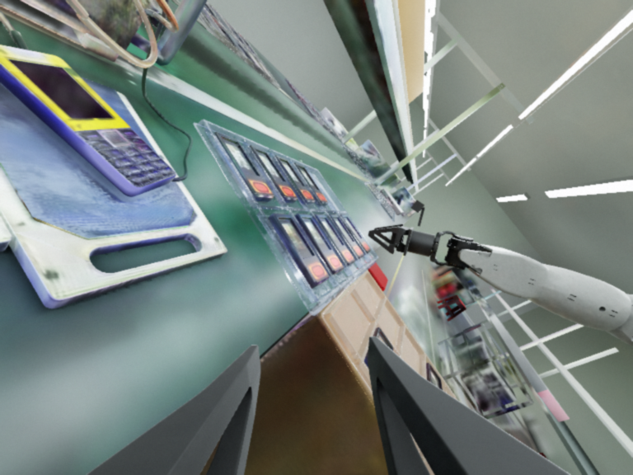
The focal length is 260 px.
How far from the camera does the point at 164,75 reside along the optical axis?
0.415 m

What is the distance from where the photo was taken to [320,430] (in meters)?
0.452

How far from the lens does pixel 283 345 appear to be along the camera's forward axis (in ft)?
1.512

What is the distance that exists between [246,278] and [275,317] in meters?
0.054

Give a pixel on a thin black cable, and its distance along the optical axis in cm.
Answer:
[185,158], 30.9 cm

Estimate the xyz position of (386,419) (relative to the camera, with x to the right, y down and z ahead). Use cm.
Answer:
(2.3, 6.0, 8.6)

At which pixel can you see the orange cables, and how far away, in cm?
(79, 12), 14.6 cm

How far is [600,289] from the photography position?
21.00 inches

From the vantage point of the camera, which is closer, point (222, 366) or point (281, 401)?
point (222, 366)

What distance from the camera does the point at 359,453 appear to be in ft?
1.405

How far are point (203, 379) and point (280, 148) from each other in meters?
0.600

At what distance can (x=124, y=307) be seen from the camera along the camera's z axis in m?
0.174

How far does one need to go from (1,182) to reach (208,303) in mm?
148

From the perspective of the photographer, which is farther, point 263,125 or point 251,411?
point 263,125

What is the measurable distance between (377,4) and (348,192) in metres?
0.609

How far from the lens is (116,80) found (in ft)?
1.027

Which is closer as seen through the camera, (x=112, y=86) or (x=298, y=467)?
(x=112, y=86)

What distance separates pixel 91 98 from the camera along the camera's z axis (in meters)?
0.218

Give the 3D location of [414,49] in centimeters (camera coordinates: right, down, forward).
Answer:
(34.1, -64.8, 90.0)
